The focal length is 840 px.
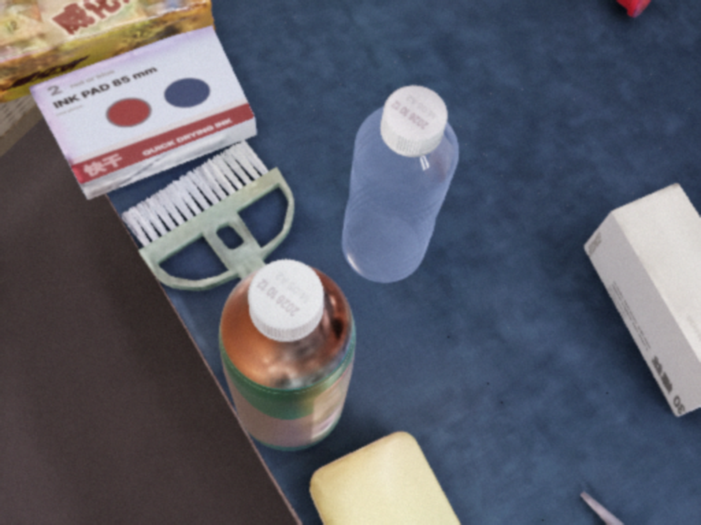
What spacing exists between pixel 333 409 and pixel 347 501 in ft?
0.23

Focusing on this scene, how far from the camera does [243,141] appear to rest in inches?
23.20

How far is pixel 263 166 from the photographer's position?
23.02 inches

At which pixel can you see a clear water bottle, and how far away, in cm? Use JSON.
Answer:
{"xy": [404, 215], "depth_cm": 45.8}

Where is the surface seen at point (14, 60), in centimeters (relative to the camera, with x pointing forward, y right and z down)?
(55.6, -22.2, -13.3)

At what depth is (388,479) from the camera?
48.6cm

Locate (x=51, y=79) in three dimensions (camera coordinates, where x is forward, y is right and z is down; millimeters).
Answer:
(580, -206, -126)

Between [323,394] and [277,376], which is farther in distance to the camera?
[323,394]

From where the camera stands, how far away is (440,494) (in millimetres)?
485

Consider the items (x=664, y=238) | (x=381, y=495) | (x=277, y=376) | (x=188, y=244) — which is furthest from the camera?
(x=188, y=244)

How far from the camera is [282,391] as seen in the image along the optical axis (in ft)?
1.22

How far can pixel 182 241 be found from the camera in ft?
1.83

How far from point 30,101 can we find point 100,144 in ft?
2.83

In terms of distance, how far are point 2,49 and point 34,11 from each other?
0.04 m

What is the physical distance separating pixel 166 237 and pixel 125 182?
5.2 centimetres

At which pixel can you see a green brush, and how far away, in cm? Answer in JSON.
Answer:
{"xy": [210, 218], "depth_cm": 56.5}

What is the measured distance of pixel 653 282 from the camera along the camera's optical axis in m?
0.51

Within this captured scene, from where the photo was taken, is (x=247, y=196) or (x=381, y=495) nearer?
(x=381, y=495)

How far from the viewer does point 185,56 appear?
59.4 cm
